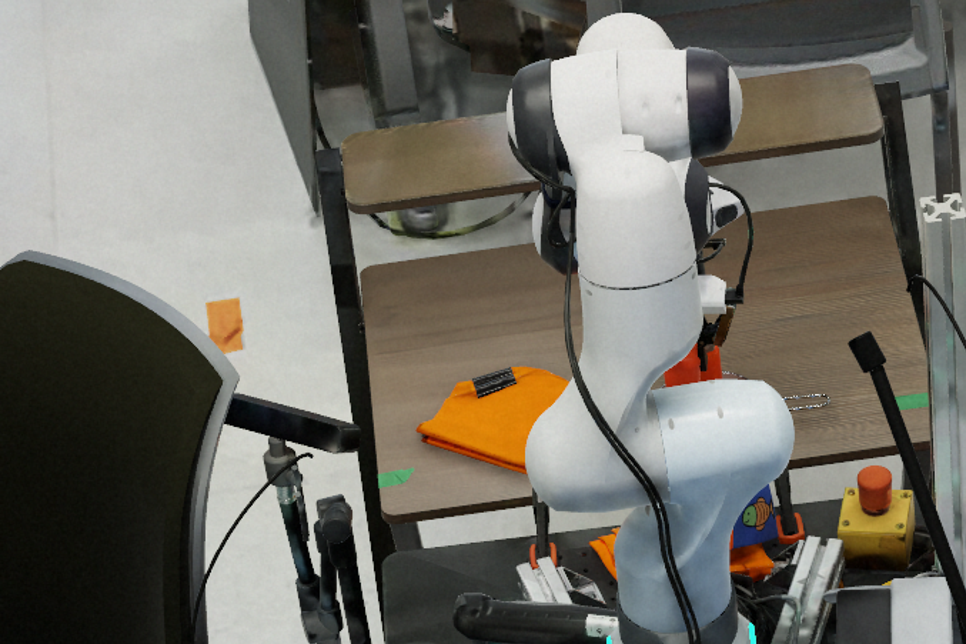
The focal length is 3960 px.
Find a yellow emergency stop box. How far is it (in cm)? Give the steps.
Pixel: (885, 516)
Edges: (885, 467), (885, 570)
Size in the image = 570 - 467 = 103 px
Physical size ~ 11.3 cm
Distance = focal length * physical size / size in the image = 3960 * 11.3 / 103 = 434.4 cm
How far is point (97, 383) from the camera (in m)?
4.047
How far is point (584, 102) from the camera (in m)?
3.660
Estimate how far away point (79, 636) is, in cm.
420.3
